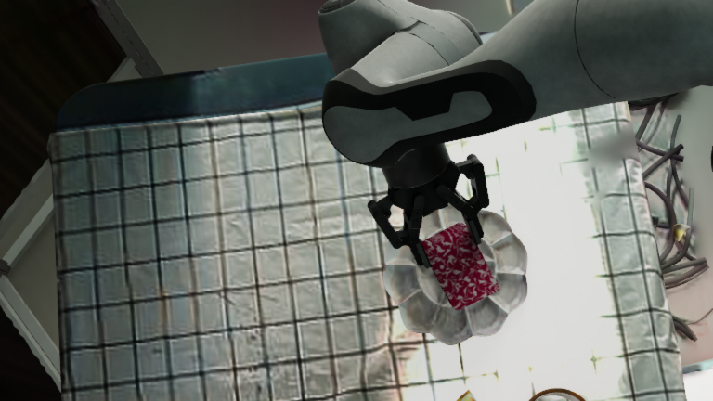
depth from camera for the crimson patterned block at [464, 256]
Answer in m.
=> 1.32
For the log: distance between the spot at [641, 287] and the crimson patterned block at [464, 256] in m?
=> 0.22
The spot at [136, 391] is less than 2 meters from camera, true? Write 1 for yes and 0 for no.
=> 1
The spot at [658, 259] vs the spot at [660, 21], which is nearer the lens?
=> spot at [660, 21]
